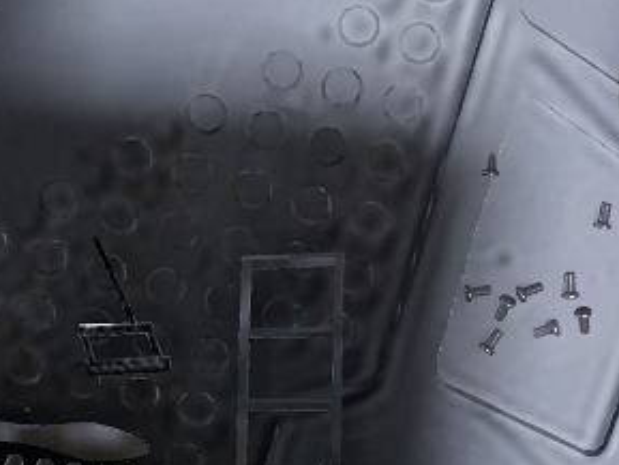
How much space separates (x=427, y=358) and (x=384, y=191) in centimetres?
2.5

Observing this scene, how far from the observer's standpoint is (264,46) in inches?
6.61

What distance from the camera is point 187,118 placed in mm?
172

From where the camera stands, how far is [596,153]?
0.560 feet

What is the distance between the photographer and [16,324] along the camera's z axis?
0.18 m

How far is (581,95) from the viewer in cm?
16.7

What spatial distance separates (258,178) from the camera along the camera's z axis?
0.17 m

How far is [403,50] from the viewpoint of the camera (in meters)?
0.17

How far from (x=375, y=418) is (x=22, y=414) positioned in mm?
51

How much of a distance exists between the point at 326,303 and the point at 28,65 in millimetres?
51

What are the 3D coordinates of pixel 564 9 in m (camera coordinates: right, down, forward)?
(0.033, -0.029, 0.165)

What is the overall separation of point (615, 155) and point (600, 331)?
26 mm

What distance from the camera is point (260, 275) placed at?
0.584ft

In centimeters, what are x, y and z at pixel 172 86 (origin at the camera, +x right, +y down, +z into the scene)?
(-1.8, -1.9, 17.0)
